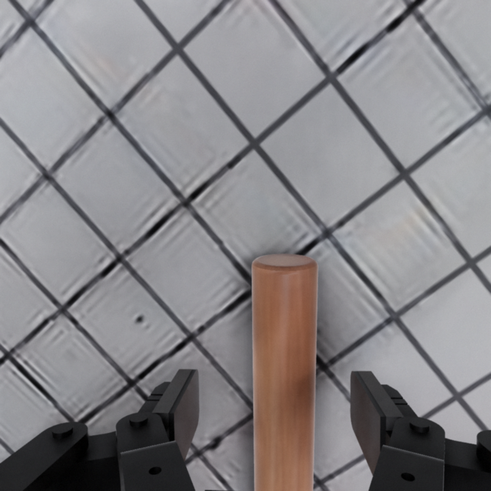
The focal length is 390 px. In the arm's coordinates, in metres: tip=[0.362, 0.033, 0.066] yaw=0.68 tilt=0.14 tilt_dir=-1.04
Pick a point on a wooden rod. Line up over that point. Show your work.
Wooden rod: at (278, 425)
Going straight down, the gripper lands at: (274, 391)
Error right in the picture ≈ 0.001 m
Error up in the picture ≈ -0.015 m
Picture right, in the arm's axes = (cos(yaw), sin(yaw)) = (cos(0.68), sin(0.68)) = (0.778, 0.629)
Picture up, in the arm's axes = (-sin(yaw), cos(yaw)) = (-0.629, 0.778)
Move = error right · picture right + error up · picture up = 0.001 · (0.778, 0.629) + (-0.015) · (-0.629, 0.778) = (0.010, -0.011) m
New position = tip + move = (0.362, 0.033) + (0.010, -0.011) = (0.372, 0.022) m
Length of the move = √(0.010² + (-0.011)²) = 0.015 m
Lined up to begin with (within 0.02 m)? 0.015 < 0.02, so yes
